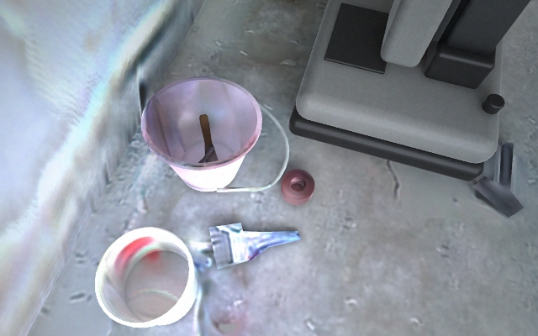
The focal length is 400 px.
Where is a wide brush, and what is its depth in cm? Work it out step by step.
Pixel: (239, 248)
Endpoints: (212, 248), (297, 231)
Size in the image = sqrt((297 - 212)**2 + (248 - 231)**2) = 87 px
True size ~ 21.0 cm
Depth = focal length * true size / size in the image = 400 * 21.0 / 87 = 96.6 cm
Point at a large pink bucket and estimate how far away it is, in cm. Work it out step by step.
Pixel: (234, 123)
Endpoints: (179, 177), (253, 97)
Size in the image = sqrt((253 - 179)**2 + (177 - 97)**2) = 109 px
True size ~ 25.5 cm
Depth = focal length * true size / size in the image = 400 * 25.5 / 109 = 93.6 cm
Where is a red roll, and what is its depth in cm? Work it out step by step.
Pixel: (291, 185)
Endpoints: (293, 204), (301, 169)
Size in the image = sqrt((301 - 293)**2 + (204 - 169)**2) = 36 px
True size ~ 9.2 cm
Depth = focal length * true size / size in the image = 400 * 9.2 / 36 = 102.2 cm
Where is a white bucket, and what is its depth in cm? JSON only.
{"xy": [126, 273], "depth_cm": 88.2}
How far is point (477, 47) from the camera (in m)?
0.869
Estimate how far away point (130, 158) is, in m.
1.072
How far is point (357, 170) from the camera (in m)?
1.072
